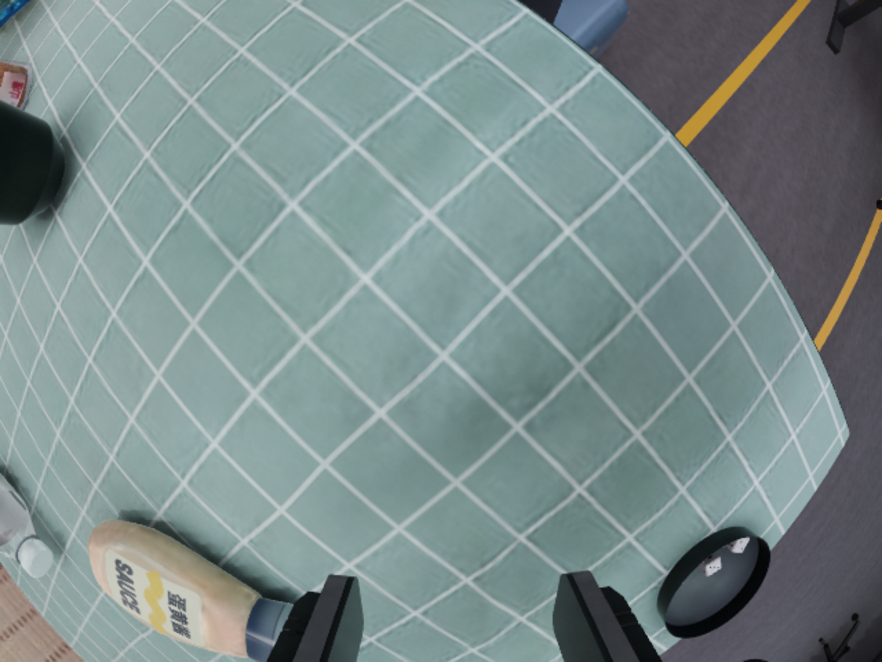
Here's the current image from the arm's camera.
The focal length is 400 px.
The fingertips lie closer to one of the black round dice tray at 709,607 and the beige sauce bottle at 139,567: the beige sauce bottle.
Measured sideways from the fingers, the position of the spot at pixel 772,346 is 182 millimeters right.
The gripper-frame move from the fingertips to the spot at pixel 531,352 is 35 millimeters right, 53 millimeters up and 95 millimeters forward.
The gripper, to aim squarely at the spot at pixel 772,346, must move in the image up.
